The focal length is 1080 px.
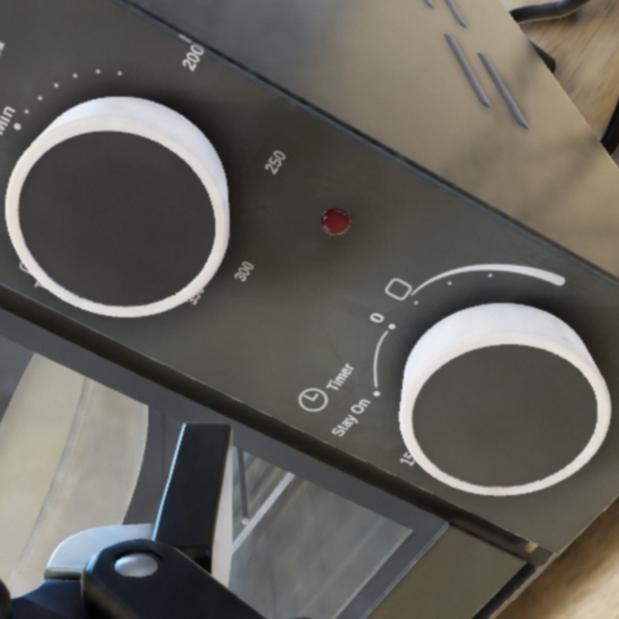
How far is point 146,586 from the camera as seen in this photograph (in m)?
0.108

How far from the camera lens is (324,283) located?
8.98 inches

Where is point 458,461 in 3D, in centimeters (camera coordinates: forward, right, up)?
(23.1, 3.2, -3.2)

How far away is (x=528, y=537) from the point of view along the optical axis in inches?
10.43

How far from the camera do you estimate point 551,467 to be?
23.0cm

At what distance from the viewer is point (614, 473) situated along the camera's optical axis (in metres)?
0.254

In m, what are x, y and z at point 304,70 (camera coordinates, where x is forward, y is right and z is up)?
(0.222, -0.001, 0.049)

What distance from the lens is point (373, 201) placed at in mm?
218

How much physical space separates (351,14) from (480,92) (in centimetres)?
3.9

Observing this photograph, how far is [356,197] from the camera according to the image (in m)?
0.217

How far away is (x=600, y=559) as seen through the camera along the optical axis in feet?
0.946

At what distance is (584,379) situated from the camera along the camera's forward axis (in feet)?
0.714

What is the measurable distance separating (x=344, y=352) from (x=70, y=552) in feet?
0.391

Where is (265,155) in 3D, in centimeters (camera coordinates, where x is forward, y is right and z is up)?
(21.3, -0.9, 3.0)
